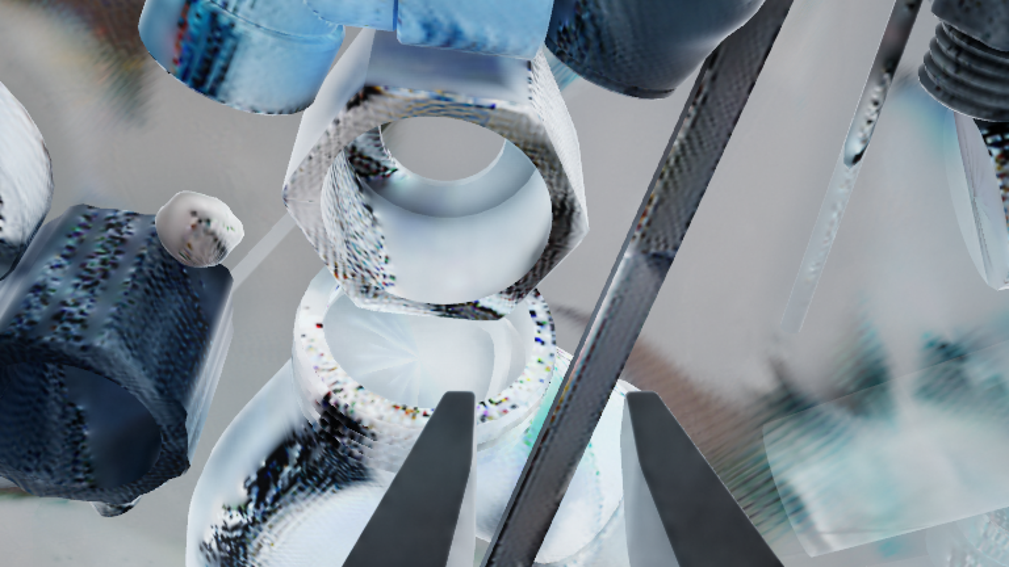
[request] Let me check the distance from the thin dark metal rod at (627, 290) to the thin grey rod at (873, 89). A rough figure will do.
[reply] Approximately 6 cm.
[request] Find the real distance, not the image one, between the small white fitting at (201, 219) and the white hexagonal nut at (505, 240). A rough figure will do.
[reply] Approximately 6 cm.
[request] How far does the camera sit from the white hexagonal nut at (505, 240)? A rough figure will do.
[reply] Approximately 18 cm.
